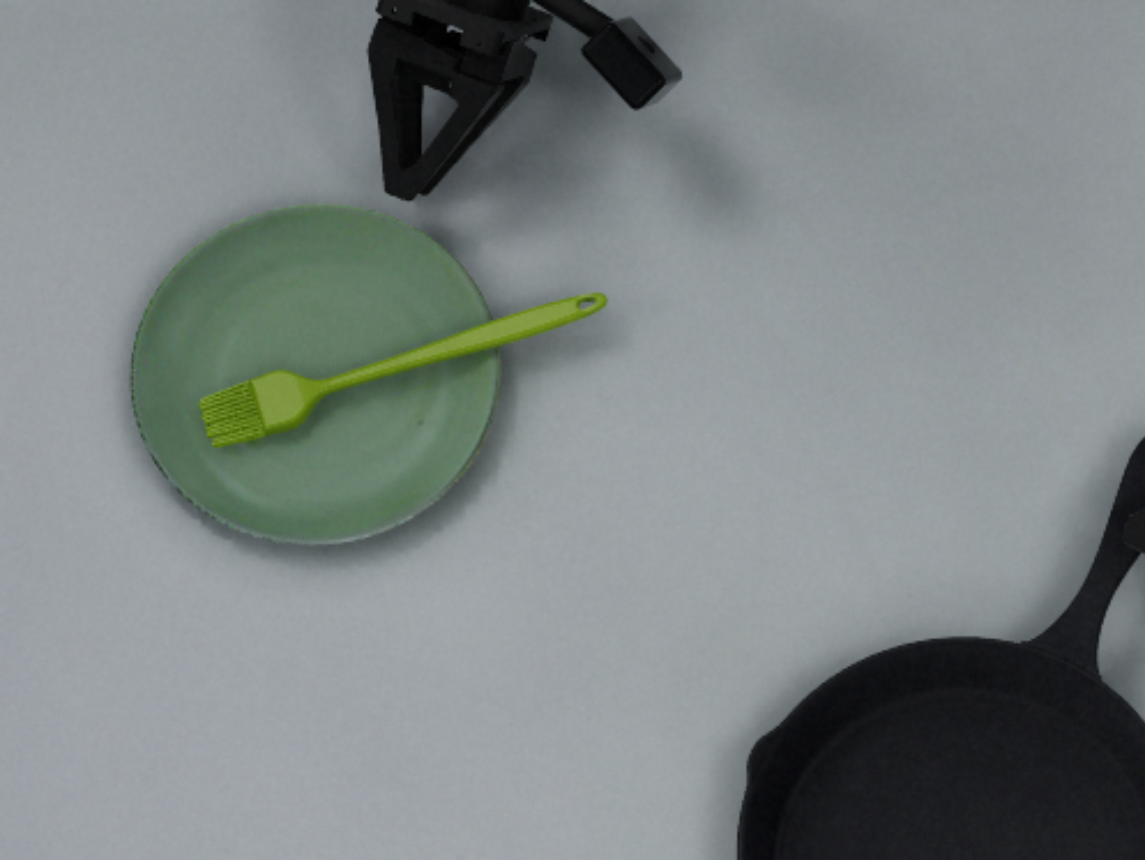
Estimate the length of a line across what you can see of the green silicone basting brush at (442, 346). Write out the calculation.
True size ≈ 20.6 cm
Opposite edges: (205, 426), (603, 293)
Size in the image = √((603 − 205)² + (426 − 293)²) = 420 px
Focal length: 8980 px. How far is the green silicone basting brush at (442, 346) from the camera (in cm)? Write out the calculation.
Depth = focal length × true size ÷ size in the image = 8980 × 20.6 ÷ 420 = 440.4 cm
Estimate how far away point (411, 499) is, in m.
4.395
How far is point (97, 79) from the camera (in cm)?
448.6
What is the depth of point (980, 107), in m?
4.492
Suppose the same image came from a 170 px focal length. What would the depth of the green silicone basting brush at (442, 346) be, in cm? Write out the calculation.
Depth = focal length × true size ÷ size in the image = 170 × 20.6 ÷ 420 = 8.3 cm
